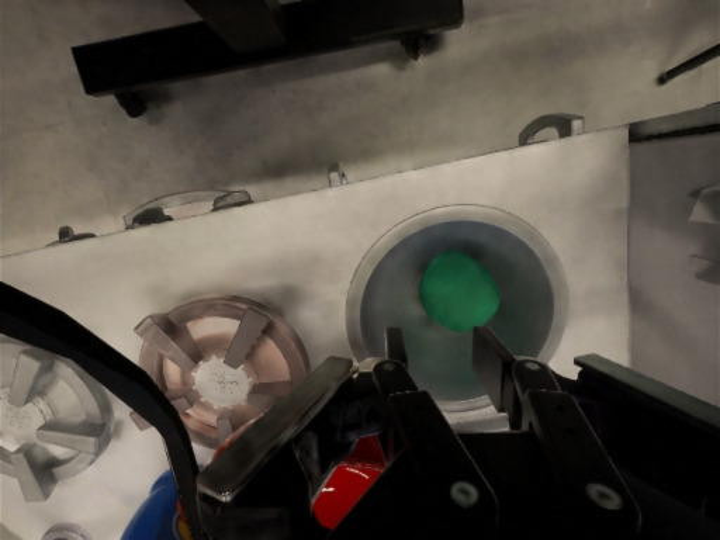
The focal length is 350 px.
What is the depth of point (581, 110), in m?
0.612
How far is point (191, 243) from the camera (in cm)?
24.8
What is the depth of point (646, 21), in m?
0.575
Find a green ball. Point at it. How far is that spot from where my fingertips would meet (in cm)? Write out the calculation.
Where the fingertips would meet: at (435, 345), depth ≈ 16.7 cm
Green ball: at (446, 281), depth ≈ 26.1 cm
Ahead = object depth - fingertip depth = 26.1 - 16.7 = 9.4 cm
Right of the fingertips ≈ 2.9 cm
Down from the fingertips ≈ -2.7 cm
Total distance = sqrt(ahead^2 + right^2 + down^2) = sqrt(9.4^2 + 2.9^2 + (-2.7)^2) = 10.2 cm
